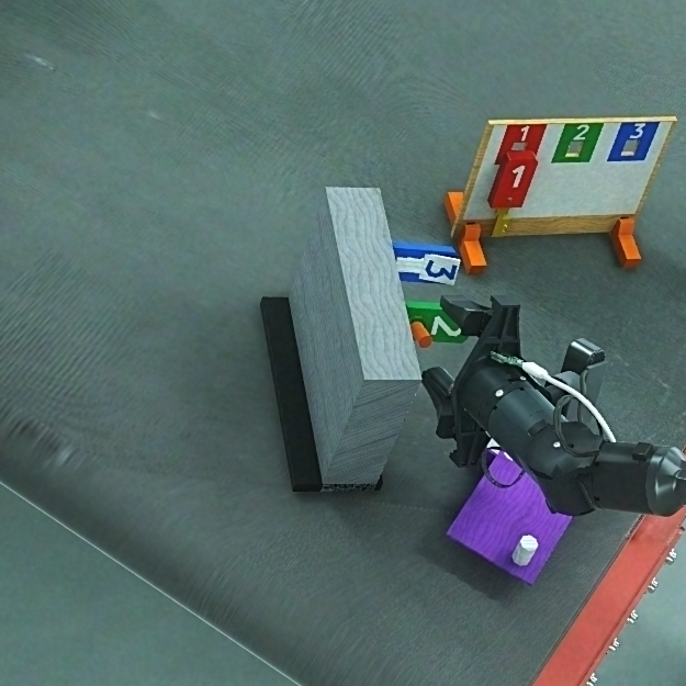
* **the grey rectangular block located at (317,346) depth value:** 7 feet
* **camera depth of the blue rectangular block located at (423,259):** 7 feet
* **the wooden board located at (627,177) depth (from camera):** 7 feet
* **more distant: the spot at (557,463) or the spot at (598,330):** the spot at (598,330)
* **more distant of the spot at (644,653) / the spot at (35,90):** the spot at (644,653)
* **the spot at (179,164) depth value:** 7 feet
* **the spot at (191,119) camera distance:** 7 feet
